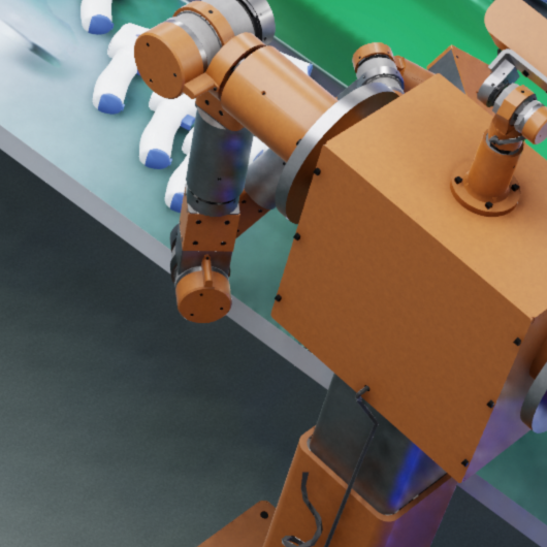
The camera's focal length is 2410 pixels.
From the camera's point of view, how much farther is point (152, 495) than the thermometer at pixel (113, 85)?
0.60 m
Distance of point (215, 8) from the lens?
2.47 m
Compute the depth of point (484, 352) in camera coordinates.
2.27 m
Which is further off, point (392, 496) or point (266, 408)?
Point (266, 408)
Which of point (350, 407) or point (100, 278) is the shorter distance from the camera?
Point (350, 407)
